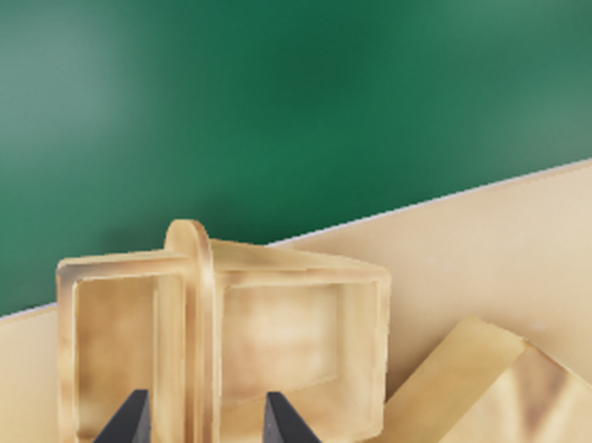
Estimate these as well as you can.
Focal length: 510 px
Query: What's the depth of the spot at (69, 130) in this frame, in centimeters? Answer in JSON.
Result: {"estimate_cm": 15.1}
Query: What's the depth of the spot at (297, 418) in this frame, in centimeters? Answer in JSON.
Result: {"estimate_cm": 9.0}
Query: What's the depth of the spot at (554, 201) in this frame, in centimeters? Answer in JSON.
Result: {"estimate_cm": 17.0}
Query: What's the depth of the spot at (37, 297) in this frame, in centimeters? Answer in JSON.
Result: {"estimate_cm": 15.0}
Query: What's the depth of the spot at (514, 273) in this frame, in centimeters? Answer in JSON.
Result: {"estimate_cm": 16.9}
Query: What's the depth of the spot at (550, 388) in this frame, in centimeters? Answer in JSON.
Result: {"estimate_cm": 14.8}
